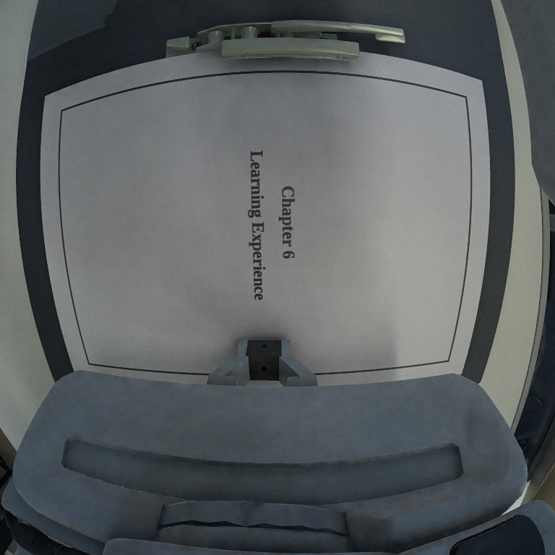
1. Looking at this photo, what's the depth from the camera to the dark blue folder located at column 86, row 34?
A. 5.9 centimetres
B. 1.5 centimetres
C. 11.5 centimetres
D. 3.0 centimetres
C
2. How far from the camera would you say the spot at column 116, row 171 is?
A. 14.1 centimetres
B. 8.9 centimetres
A
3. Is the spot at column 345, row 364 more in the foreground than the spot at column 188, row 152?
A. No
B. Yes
A
